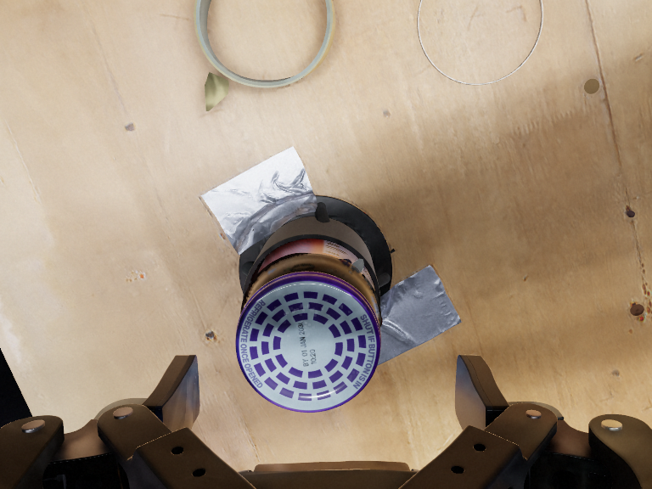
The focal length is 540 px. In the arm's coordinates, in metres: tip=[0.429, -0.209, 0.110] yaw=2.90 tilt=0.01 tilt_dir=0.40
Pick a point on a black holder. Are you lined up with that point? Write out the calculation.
Black holder: at (375, 254)
Spot straight below the gripper: (329, 317)
Error right in the picture ≈ 0.031 m
Error up in the picture ≈ -0.001 m
Picture right, in the arm's axes = (cos(yaw), sin(yaw)) = (cos(2.90), sin(2.90)) = (-0.971, 0.239)
Picture up, in the arm's axes = (-sin(yaw), cos(yaw)) = (-0.239, -0.971)
Move = error right × picture right + error up × picture up = 0.031 × (-0.971, 0.239) + (-0.001) × (-0.239, -0.971) = (-0.030, 0.008) m
Target = tip + move = (0.429, -0.209) + (-0.030, 0.008) = (0.399, -0.201) m
Length of the move = √((-0.030)² + 0.008²) = 0.031 m
Lined up (within 0.02 m)? 0.031 ≥ 0.02, so no
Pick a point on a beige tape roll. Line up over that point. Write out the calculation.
Beige tape roll: at (200, 21)
Spot straight below the gripper: (329, 317)
Error right in the picture ≈ -0.077 m
Error up in the picture ≈ 0.145 m
Picture right, in the arm's axes = (cos(yaw), sin(yaw)) = (cos(2.90), sin(2.90)) = (-0.971, 0.239)
Picture up, in the arm's axes = (-sin(yaw), cos(yaw)) = (-0.239, -0.971)
Move = error right × picture right + error up × picture up = -0.077 × (-0.971, 0.239) + 0.145 × (-0.239, -0.971) = (0.040, -0.159) m
Target = tip + move = (0.429, -0.209) + (0.040, -0.159) = (0.469, -0.368) m
Length of the move = √(0.040² + (-0.159)²) = 0.164 m
Lined up already (within 0.02 m)? 0.164 ≥ 0.02, so no
